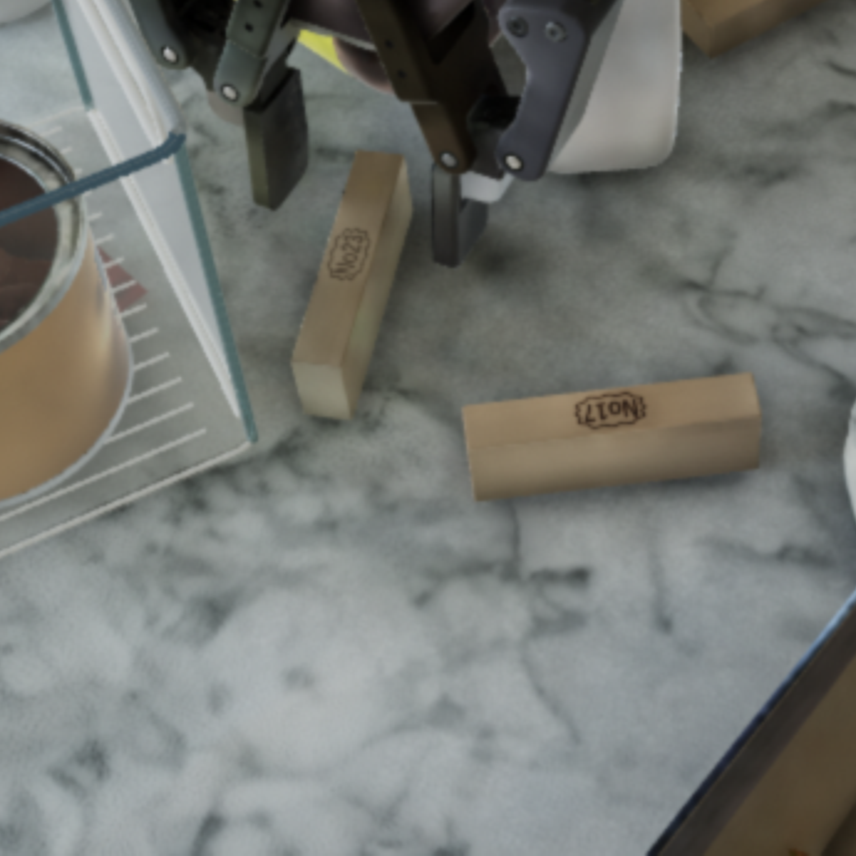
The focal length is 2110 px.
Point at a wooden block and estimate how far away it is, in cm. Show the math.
Pixel: (542, 442)
Edge pixels: (466, 454), (761, 420)
Apparent span = sqrt((761 - 466)^2 + (454 - 420)^2) = 297 px
Physical span: about 7.5 cm
Distance = focal length * physical span / apparent span = 2110 * 7.5 / 297 = 53.3 cm
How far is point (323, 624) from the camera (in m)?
0.537
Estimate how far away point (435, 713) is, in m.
0.519
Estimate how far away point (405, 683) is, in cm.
52.4
